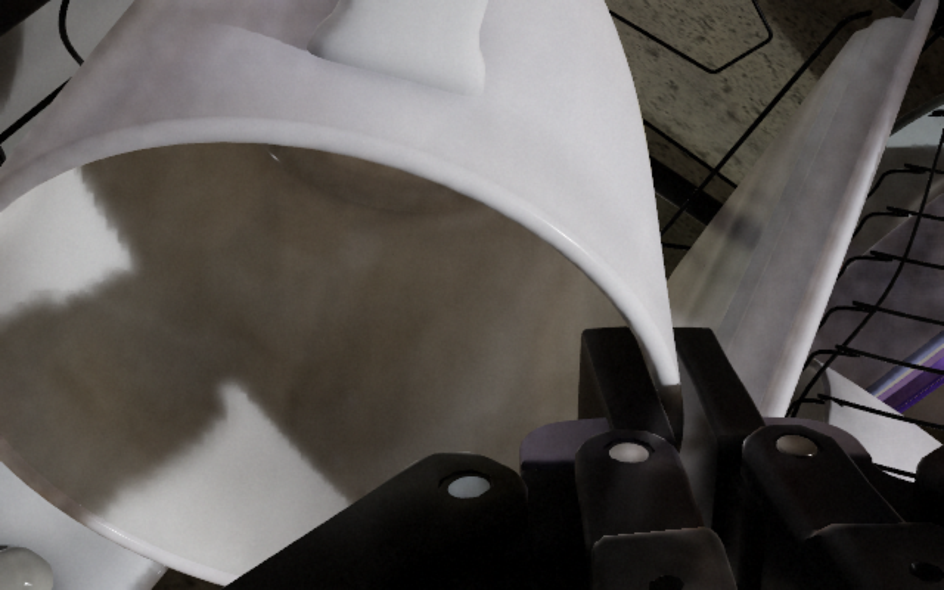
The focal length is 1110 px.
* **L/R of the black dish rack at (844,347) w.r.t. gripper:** right
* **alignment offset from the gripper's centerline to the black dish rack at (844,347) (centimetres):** 9.3 right, 6.0 down
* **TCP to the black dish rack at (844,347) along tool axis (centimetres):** 15.5
